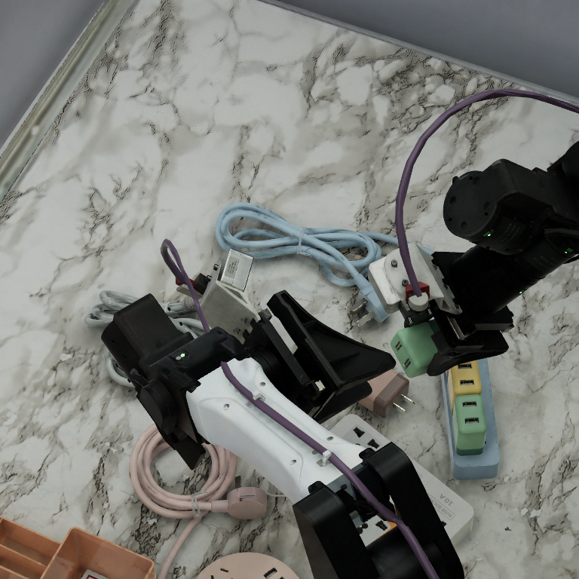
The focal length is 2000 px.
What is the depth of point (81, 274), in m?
2.043
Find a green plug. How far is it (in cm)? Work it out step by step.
Position in the image: (472, 435)
Edges: (467, 395), (471, 455)
Span in pixels = √((471 - 467)² + (455 - 395)²) = 60 px
True span ≈ 5.8 cm
Depth = focal length · true span / span in pixels = 2000 · 5.8 / 60 = 193.3 cm
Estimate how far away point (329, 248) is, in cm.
201.8
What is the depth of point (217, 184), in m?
2.109
